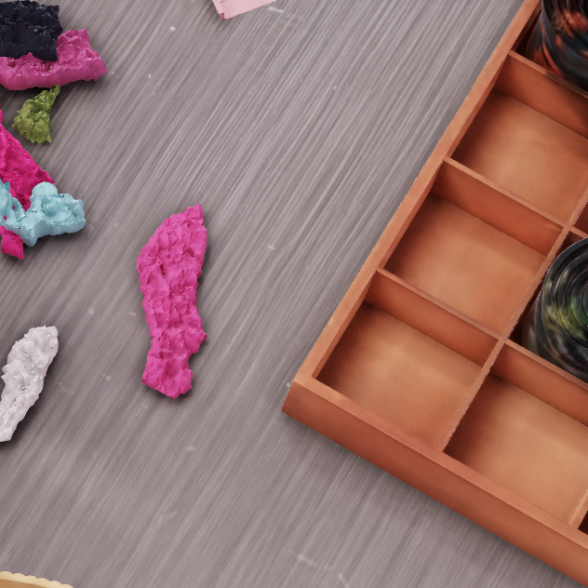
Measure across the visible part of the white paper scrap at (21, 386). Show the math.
Actual span ≈ 2.2 cm
Endpoints: (2, 379), (38, 393)
Span in pixels = √((38 − 2)² + (393 − 379)²) = 39 px
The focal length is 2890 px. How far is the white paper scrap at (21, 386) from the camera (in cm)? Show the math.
Depth = focal length × actual span ÷ span in pixels = 2890 × 2.2 ÷ 39 = 163.0 cm
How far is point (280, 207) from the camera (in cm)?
171.7
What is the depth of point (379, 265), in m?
1.655
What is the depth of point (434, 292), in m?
1.699
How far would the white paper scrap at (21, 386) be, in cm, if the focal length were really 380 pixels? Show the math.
Depth = focal length × actual span ÷ span in pixels = 380 × 2.2 ÷ 39 = 21.4 cm
